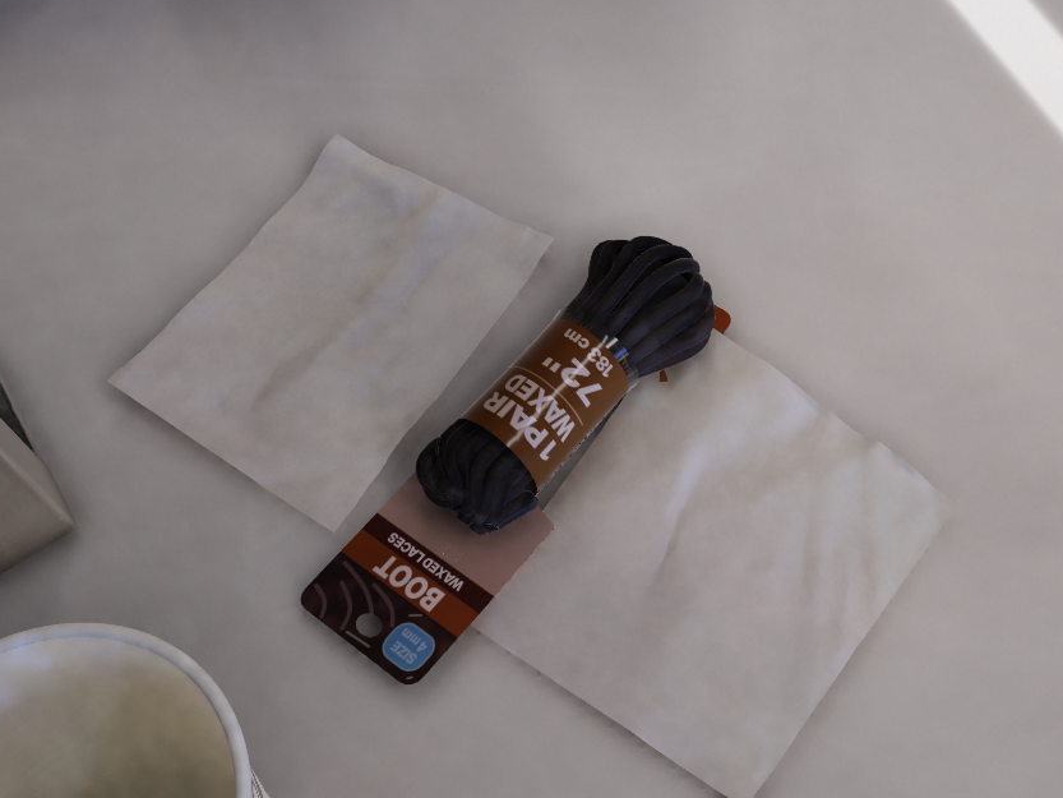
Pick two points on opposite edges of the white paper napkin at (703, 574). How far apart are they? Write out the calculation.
True span ≈ 11.0 cm
Edges: (606, 715), (820, 406)
Span in pixels = √((820 − 606)² + (715 − 406)²) = 376 px
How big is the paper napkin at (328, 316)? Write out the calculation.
True span ≈ 11.4 cm
Edges: (220, 457), (431, 182)
Span in pixels = √((431 − 220)² + (457 − 182)²) = 347 px
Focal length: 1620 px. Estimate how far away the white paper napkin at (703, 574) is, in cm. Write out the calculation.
Distance = focal length × true span ÷ span in pixels = 1620 × 11.0 ÷ 376 = 47.4 cm
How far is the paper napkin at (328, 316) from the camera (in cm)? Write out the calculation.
Distance = focal length × true span ÷ span in pixels = 1620 × 11.4 ÷ 347 = 53.2 cm
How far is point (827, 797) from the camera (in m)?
0.420
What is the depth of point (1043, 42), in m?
0.539
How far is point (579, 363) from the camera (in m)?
0.463
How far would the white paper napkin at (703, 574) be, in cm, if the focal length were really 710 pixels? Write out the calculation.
Distance = focal length × true span ÷ span in pixels = 710 × 11.0 ÷ 376 = 20.8 cm
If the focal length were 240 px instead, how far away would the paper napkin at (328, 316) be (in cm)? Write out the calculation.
Distance = focal length × true span ÷ span in pixels = 240 × 11.4 ÷ 347 = 7.9 cm
